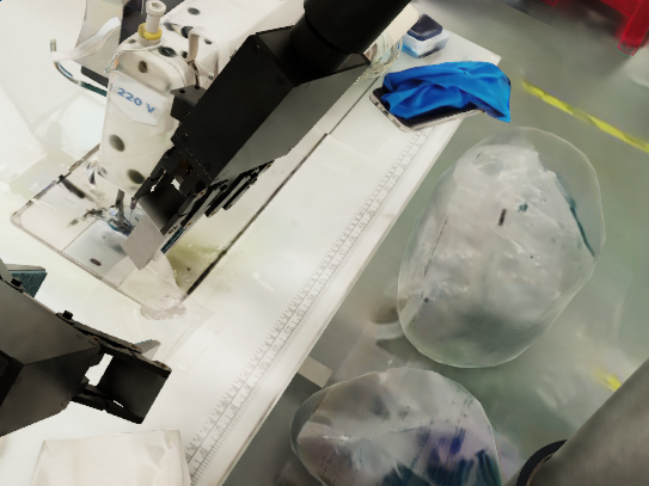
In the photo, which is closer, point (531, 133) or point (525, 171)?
point (525, 171)

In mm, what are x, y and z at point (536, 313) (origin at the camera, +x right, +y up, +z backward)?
(384, -128, -1683)

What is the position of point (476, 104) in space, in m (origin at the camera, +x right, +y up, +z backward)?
(0.194, 0.179, -1.161)

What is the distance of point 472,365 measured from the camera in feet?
6.03

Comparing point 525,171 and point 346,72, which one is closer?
point 346,72

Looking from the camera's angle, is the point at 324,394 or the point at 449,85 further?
the point at 324,394

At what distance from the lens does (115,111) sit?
0.73 m

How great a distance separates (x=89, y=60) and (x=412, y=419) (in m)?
0.97

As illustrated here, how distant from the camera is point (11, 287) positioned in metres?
0.46

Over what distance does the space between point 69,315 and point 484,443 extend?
1.21 m

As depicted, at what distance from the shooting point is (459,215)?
1653 millimetres

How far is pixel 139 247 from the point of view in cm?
63.3

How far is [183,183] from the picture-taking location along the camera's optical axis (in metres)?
0.55

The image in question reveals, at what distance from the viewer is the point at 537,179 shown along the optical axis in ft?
5.36

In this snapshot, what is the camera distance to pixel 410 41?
1213 mm

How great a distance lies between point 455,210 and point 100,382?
1.23m

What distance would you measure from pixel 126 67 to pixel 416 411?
1.00 m

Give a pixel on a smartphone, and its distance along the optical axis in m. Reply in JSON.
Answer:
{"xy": [439, 118], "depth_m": 1.126}

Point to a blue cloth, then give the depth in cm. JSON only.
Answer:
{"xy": [448, 79], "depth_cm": 114.7}
